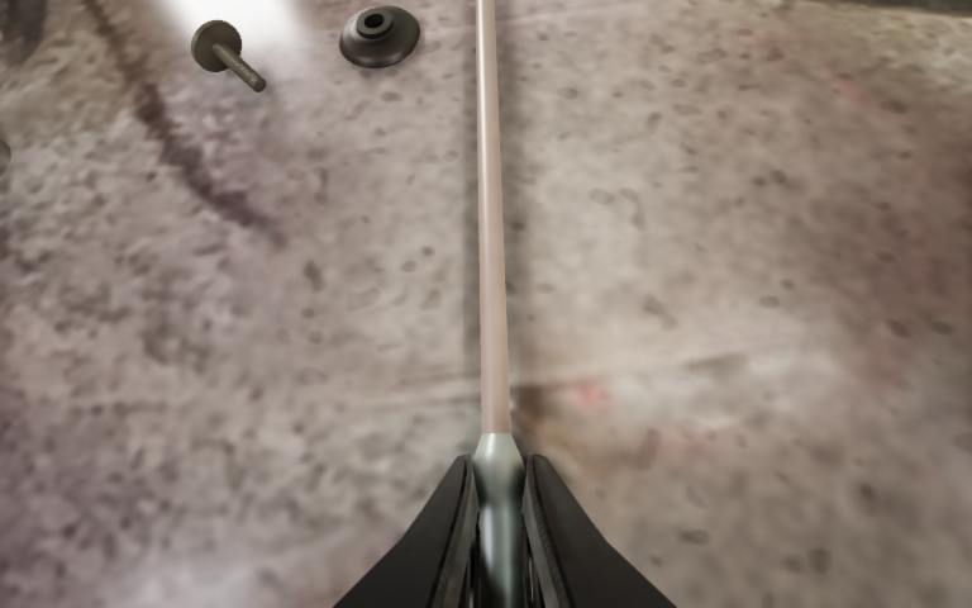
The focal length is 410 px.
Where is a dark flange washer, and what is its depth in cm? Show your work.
Position in the image: (389, 44)
Edge pixels: (340, 36), (419, 36)
Span in the image = 419 - 340 = 79 px
Real span ≈ 3.1 cm
Depth = focal length × real span / span in the image = 410 × 3.1 / 79 = 16.1 cm
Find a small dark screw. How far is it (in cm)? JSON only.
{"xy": [218, 46], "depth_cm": 15.0}
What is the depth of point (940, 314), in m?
0.11
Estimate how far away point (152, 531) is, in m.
0.11
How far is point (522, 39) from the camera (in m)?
0.15
